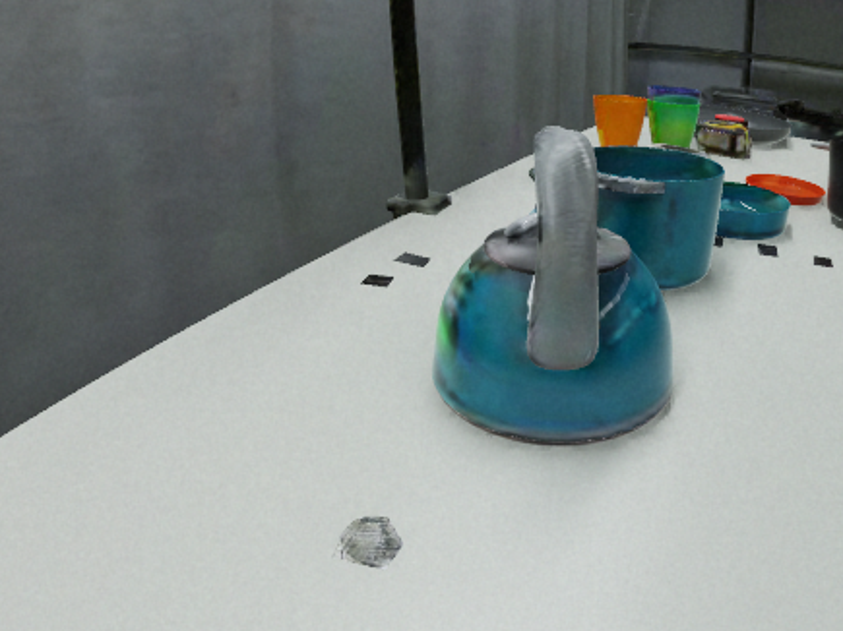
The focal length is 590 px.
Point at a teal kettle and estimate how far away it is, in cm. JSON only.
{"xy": [566, 324], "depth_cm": 22.8}
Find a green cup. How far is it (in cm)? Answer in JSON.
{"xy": [683, 117], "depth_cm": 76.9}
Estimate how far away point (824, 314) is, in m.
0.367
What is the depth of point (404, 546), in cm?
19.8
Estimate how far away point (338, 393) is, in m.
0.287
